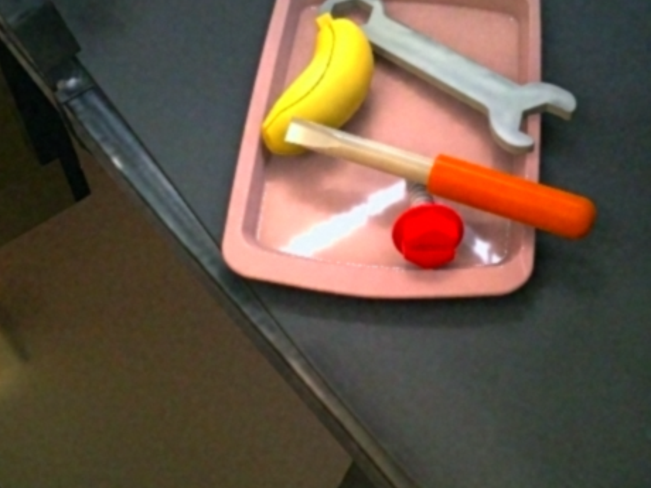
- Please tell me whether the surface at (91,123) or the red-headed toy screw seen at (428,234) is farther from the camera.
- The surface at (91,123) is the farther one.
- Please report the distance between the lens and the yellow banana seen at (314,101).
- About 55.8 centimeters from the camera.
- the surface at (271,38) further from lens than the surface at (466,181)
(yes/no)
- yes
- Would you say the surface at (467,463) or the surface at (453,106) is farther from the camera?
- My answer is the surface at (453,106).
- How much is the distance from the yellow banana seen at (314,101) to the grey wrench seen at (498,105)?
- Around 9.5 centimeters, point to point.
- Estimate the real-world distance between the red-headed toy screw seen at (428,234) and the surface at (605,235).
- That's roughly 9.5 centimeters.
